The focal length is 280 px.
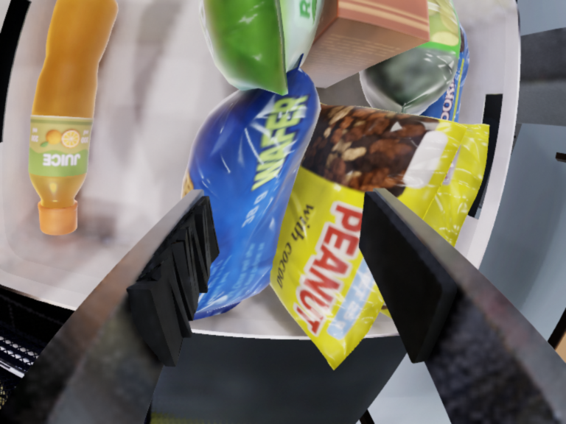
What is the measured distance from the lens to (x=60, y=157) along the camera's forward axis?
0.439 feet

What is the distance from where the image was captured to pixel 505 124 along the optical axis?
14.5 centimetres

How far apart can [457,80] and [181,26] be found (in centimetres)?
19.6

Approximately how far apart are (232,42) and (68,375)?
0.074 m

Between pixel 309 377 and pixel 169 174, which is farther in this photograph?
pixel 309 377

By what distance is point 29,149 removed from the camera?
127 mm

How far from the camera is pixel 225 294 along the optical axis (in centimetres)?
12.6

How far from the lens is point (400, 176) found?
0.340ft

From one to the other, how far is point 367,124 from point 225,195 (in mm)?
67

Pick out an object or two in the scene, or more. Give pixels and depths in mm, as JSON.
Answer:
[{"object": "black utensil rack", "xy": [22, 340], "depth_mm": 200}, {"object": "orange juice bottle", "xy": [55, 110], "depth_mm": 123}]

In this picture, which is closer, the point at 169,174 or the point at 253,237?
the point at 253,237

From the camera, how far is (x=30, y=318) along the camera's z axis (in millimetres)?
202

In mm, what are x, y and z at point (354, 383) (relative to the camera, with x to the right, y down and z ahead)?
(84, 204, 288)

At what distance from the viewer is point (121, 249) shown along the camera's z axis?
0.598ft

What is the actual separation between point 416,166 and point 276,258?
7.7 centimetres

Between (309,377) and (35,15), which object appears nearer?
(35,15)

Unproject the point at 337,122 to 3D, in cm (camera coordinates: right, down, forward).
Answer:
(2.6, -4.2, 12.6)

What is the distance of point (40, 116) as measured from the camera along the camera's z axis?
0.120 m
